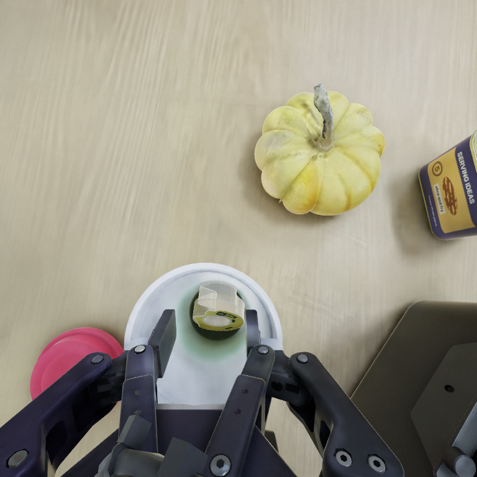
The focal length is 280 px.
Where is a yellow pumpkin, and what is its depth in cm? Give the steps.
Pixel: (305, 158)
Endpoints: (263, 124), (376, 185)
Size in the image = √((376 − 263)² + (185 − 124)²) = 128 px
Actual size ≈ 13.4 cm
Depth = focal length × actual size / size in the image = 280 × 13.4 / 128 = 29.3 cm
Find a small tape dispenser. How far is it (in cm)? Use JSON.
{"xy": [223, 308], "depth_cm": 25.4}
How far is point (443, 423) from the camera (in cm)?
16.4
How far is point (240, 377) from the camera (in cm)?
11.4
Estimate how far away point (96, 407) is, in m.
0.131
